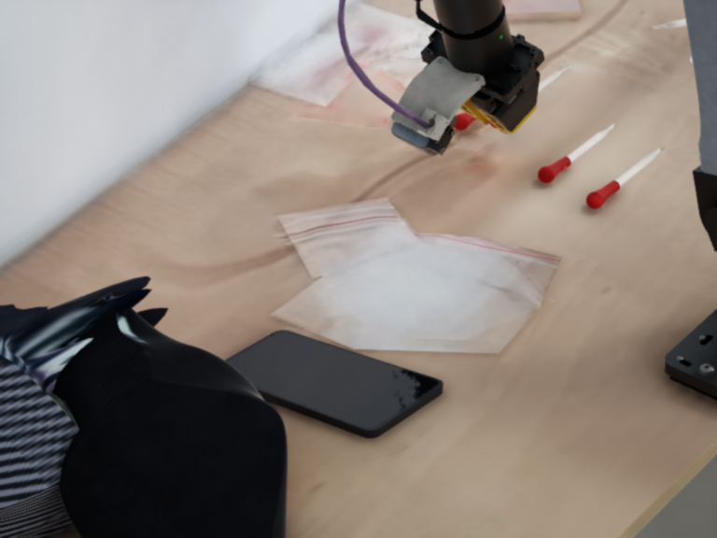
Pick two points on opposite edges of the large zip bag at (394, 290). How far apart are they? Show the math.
Real size ≈ 19.8 cm
Edges: (305, 288), (545, 295)
Size in the image = √((545 − 305)² + (295 − 288)²) = 240 px
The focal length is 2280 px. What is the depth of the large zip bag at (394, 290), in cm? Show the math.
Depth = focal length × real size ÷ size in the image = 2280 × 19.8 ÷ 240 = 188.1 cm
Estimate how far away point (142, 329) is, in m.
1.626
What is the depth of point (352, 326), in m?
1.844
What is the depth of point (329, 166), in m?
2.037
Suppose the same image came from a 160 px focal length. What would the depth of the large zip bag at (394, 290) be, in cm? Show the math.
Depth = focal length × real size ÷ size in the image = 160 × 19.8 ÷ 240 = 13.2 cm
